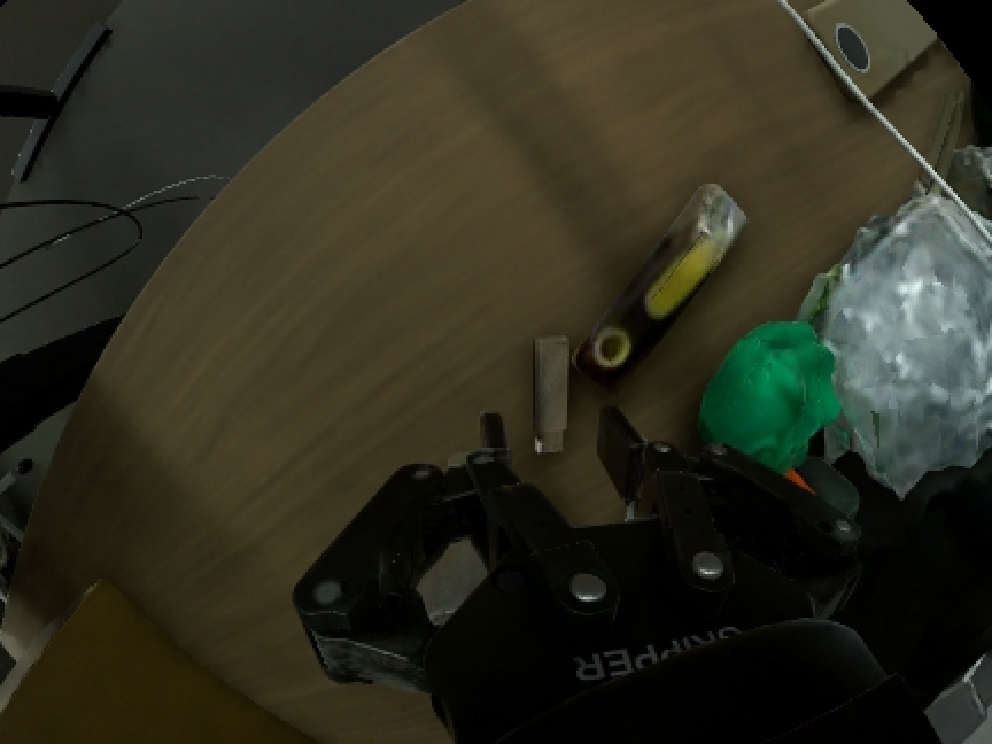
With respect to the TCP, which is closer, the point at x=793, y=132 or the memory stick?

the memory stick

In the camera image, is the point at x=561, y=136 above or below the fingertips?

above

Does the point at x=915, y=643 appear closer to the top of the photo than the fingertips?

no

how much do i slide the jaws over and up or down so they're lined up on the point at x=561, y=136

right 0.5 cm / up 11.9 cm

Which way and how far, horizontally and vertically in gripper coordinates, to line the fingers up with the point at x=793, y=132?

right 12.6 cm / up 14.9 cm

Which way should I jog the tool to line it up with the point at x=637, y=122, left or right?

right

